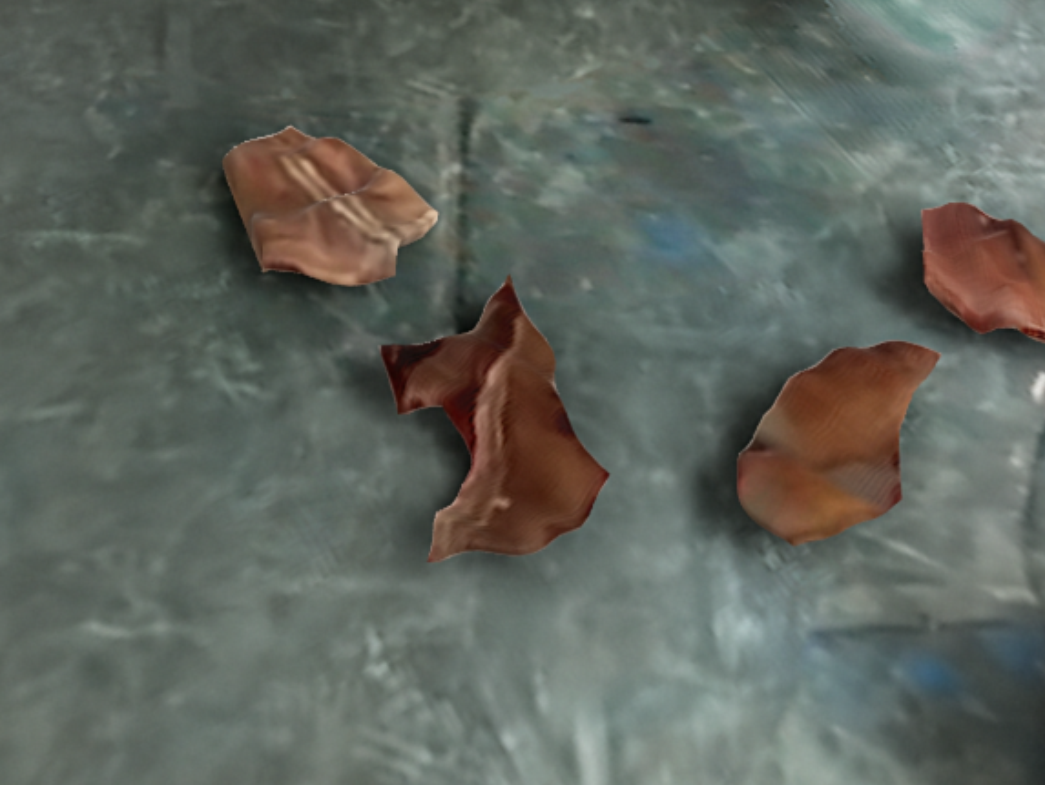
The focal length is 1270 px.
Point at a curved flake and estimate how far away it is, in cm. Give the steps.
Position in the image: (823, 482)
Endpoints: (762, 419), (900, 457)
Apparent size = √((900 - 762)² + (457 - 419)²) = 143 px
Physical size ≈ 1.6 cm
Depth = focal length · physical size / apparent size = 1270 · 1.6 / 143 = 14.2 cm
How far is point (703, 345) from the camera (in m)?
0.157
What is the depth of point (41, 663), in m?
0.130
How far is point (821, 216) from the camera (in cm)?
17.0
